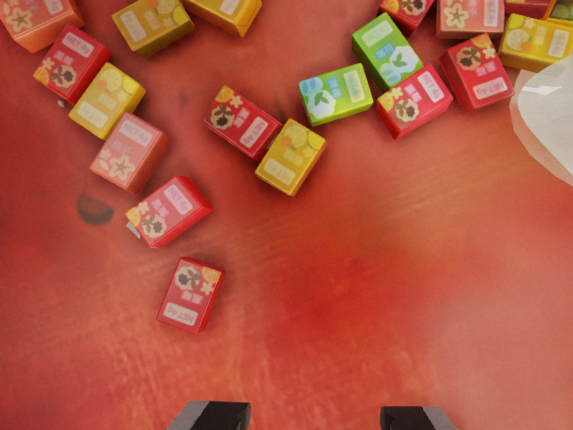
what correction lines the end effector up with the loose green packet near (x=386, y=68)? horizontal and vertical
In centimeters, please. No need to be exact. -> Right: 3cm / up: 11cm
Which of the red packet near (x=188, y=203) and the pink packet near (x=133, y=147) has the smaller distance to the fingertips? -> The red packet
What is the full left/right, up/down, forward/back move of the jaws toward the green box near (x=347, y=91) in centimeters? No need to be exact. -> Right: 1cm / up: 11cm / forward: 3cm
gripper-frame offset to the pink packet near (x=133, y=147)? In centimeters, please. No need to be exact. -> Left: 7cm / up: 8cm / forward: 3cm
